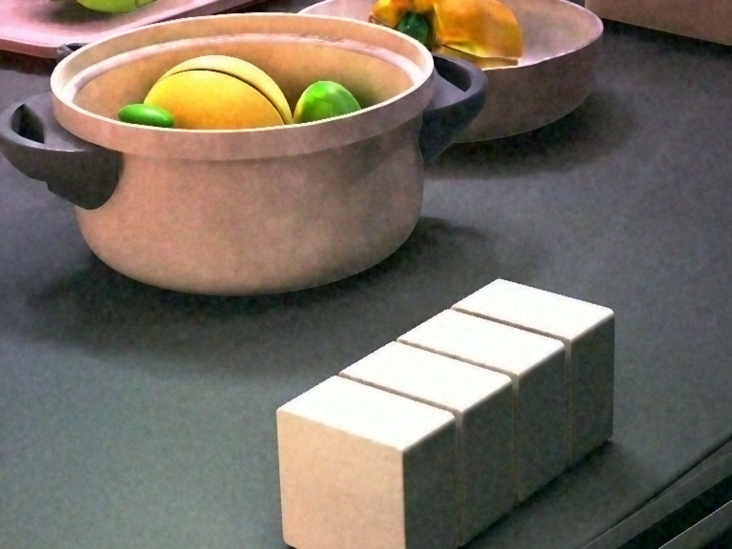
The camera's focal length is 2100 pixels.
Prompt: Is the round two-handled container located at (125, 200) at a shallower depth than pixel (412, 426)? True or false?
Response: False

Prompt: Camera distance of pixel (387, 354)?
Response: 50 centimeters

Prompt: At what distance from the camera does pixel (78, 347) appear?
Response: 60 centimeters

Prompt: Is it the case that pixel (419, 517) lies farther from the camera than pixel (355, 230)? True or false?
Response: False

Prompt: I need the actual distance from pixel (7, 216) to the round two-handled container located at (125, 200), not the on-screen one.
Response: 9 centimeters

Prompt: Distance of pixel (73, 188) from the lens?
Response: 61 centimeters

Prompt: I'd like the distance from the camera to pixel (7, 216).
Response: 69 centimeters

